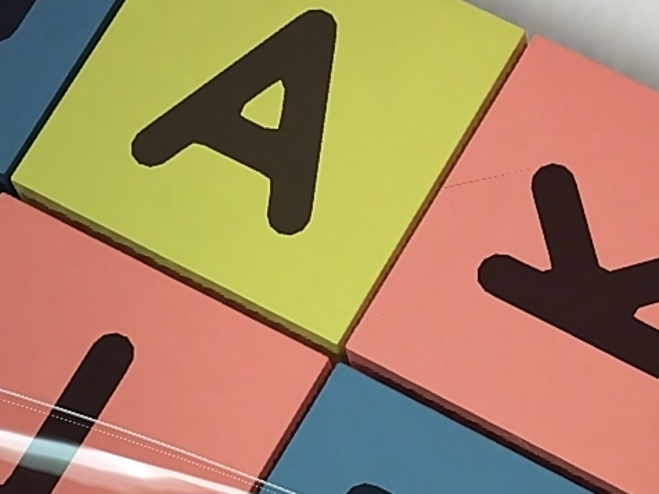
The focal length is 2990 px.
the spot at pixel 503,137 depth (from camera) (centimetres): 38.2
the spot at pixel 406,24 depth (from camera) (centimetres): 38.9
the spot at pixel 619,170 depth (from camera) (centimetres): 37.8
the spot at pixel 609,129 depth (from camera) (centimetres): 38.0
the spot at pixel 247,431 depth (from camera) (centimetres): 37.1
